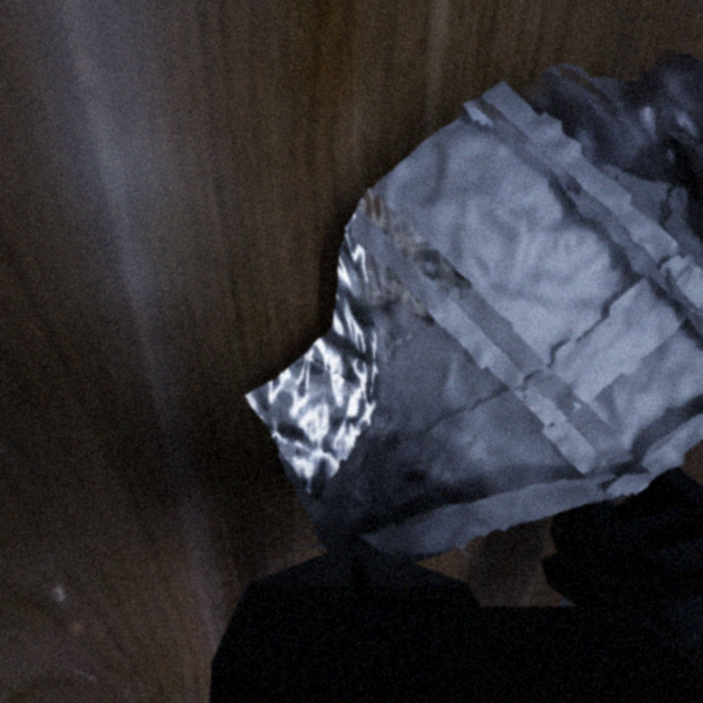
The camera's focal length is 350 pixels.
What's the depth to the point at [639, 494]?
19.0 centimeters
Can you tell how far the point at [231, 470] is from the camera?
15.4 centimeters
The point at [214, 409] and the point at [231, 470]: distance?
3.2 centimeters
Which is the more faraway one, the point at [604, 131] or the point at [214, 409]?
The point at [214, 409]
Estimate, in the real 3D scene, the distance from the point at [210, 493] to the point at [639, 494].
22.1 centimeters
